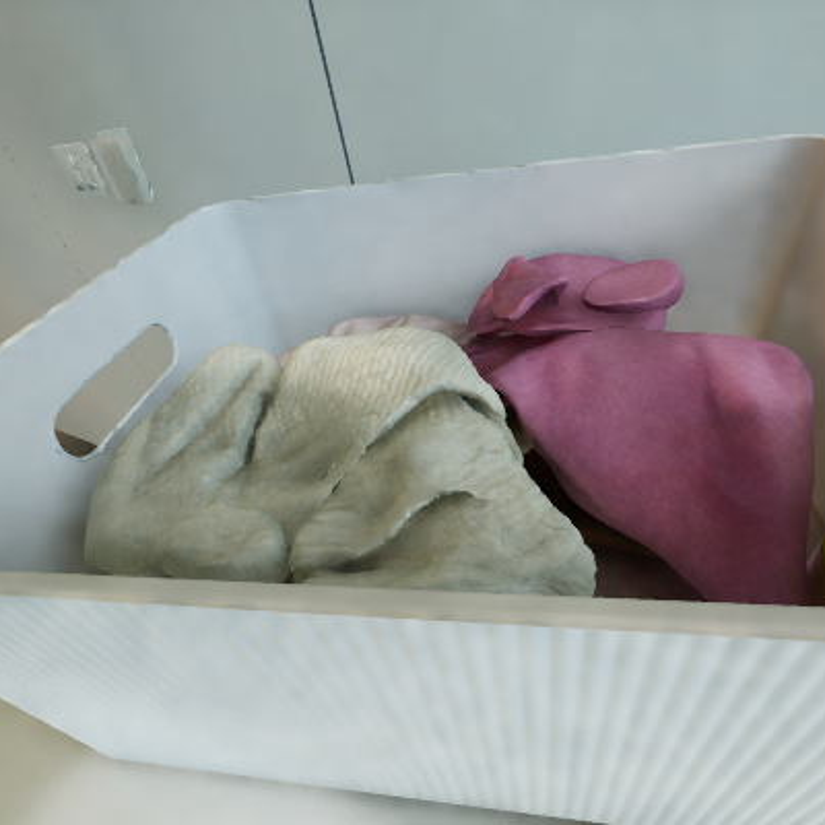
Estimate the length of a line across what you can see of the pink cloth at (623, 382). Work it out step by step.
Actual size ≈ 18.1 cm
Edges: (491, 282), (808, 521)
Size in pixels = √((808 - 491)² + (521 - 282)²) = 397 px
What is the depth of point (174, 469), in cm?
20.9
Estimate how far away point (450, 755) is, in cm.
16.1
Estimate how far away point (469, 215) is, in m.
0.33
